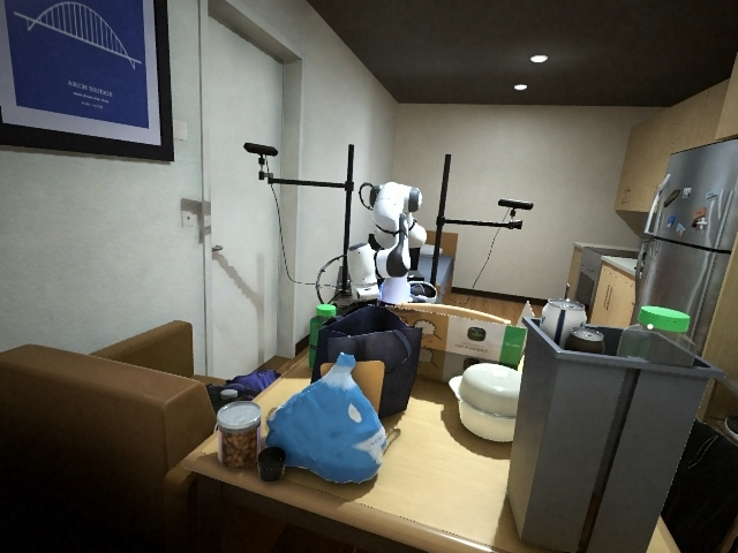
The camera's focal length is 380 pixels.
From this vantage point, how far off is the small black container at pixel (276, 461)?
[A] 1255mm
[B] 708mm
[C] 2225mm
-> B
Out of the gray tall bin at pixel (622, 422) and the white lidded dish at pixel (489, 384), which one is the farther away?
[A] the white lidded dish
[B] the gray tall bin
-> A
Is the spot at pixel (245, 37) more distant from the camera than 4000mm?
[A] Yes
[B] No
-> B
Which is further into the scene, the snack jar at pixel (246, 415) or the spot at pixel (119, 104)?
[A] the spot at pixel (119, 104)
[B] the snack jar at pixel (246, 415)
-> A
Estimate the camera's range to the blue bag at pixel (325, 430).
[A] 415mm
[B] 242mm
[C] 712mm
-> C
